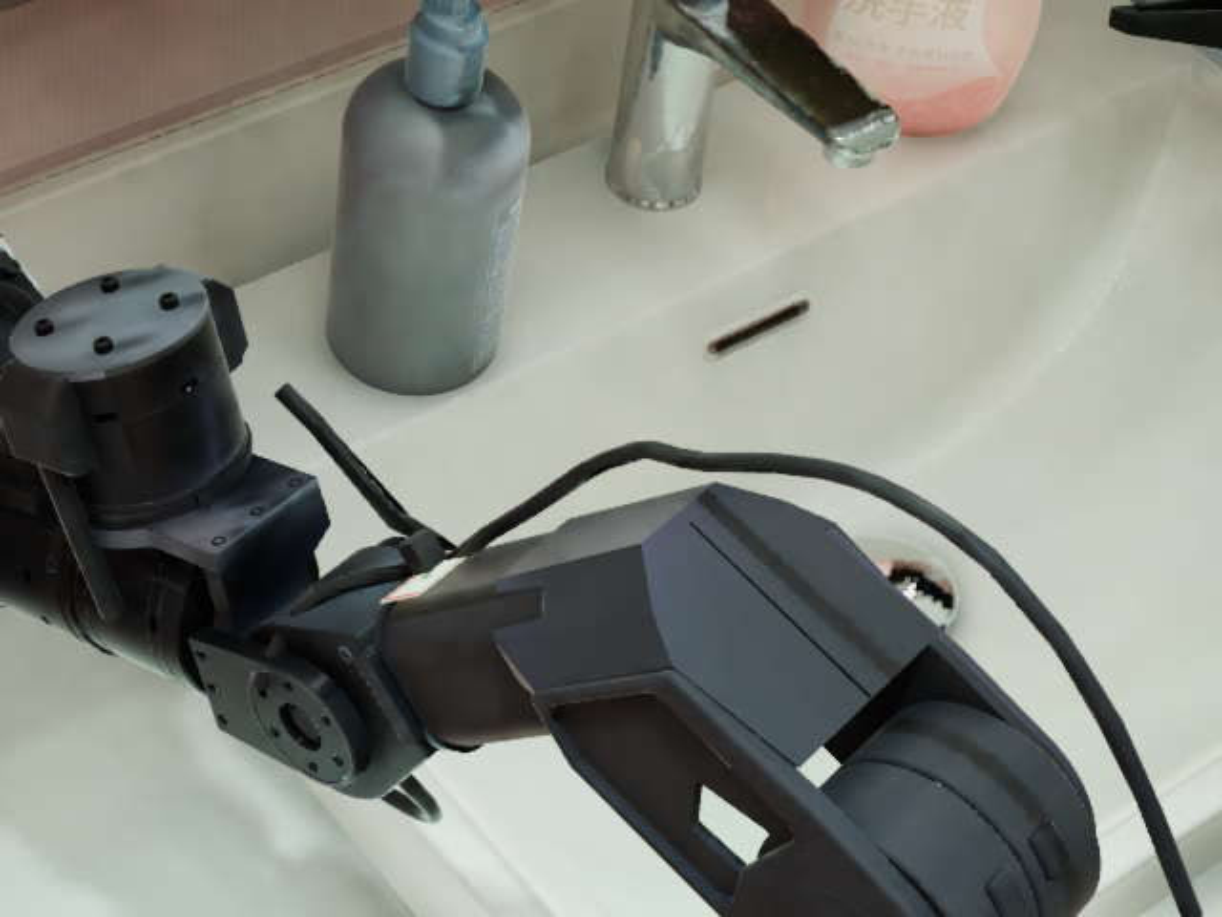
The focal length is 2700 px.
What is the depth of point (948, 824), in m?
0.617
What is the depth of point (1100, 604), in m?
1.217
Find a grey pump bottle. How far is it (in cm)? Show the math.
Pixel: (447, 218)
Opposite edges: (334, 216), (515, 240)
Size in pixels = √((515 - 334)² + (240 - 216)²) = 183 px
Physical size ≈ 7.2 cm
Distance = focal length × physical size / size in pixels = 2700 × 7.2 / 183 = 106.2 cm
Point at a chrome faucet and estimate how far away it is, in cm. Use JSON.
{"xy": [684, 77], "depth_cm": 115.4}
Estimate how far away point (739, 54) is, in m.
1.100
